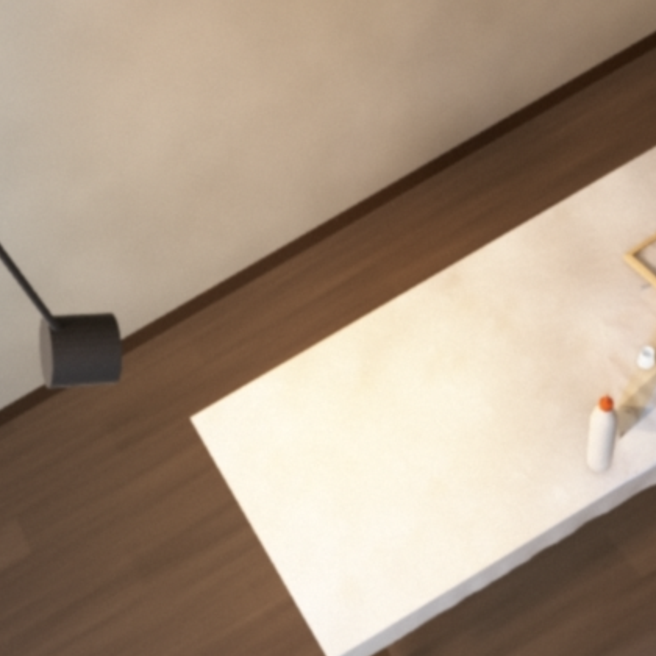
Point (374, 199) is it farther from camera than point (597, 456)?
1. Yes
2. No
1
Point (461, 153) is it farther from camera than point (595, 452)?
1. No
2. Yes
2
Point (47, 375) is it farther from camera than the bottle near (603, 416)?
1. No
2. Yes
1
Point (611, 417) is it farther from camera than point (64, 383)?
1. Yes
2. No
1
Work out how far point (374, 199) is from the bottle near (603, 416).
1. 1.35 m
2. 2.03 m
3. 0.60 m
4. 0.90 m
2
